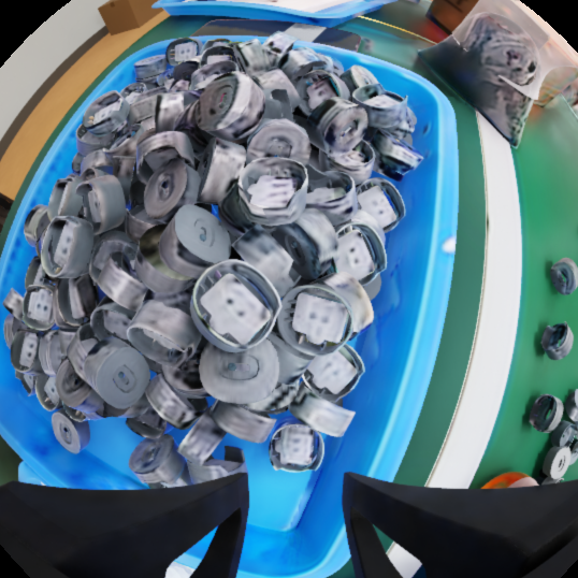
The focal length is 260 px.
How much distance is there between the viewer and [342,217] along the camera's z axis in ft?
0.340

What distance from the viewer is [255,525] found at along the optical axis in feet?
0.335

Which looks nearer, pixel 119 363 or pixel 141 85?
pixel 119 363

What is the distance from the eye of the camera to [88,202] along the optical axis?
0.096m

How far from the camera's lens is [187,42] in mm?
130

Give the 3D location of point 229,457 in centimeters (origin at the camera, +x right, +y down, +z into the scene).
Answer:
(-3.1, 8.4, 11.0)

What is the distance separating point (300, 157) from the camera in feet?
0.321

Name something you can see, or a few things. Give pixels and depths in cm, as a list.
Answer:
- empty housing (538, 422): 11.2 cm

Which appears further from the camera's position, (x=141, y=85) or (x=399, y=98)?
(x=141, y=85)

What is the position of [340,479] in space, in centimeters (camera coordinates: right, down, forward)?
(2.3, 8.8, 9.7)

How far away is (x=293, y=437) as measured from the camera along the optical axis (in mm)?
108

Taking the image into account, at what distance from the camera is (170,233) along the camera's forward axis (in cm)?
8.1

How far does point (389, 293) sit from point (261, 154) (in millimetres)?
85

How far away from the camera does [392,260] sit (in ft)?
0.413

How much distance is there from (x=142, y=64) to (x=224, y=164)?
0.162m

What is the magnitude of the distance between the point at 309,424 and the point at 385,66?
0.217 meters

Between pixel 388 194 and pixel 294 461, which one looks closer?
pixel 294 461

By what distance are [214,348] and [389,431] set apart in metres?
0.074
